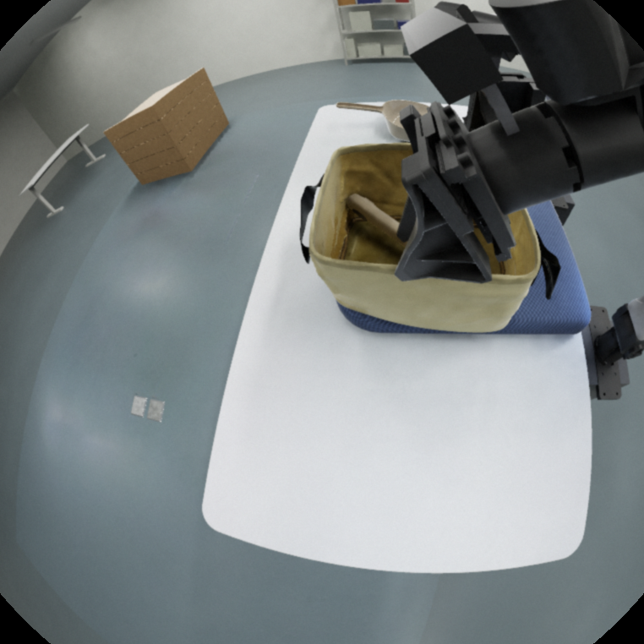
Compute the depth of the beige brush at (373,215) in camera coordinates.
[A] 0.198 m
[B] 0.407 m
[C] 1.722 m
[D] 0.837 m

B

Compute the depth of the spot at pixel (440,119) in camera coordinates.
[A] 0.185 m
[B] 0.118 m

B

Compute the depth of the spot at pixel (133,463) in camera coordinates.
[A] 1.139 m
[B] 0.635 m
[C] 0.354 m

A

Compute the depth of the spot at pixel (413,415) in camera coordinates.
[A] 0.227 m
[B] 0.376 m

B

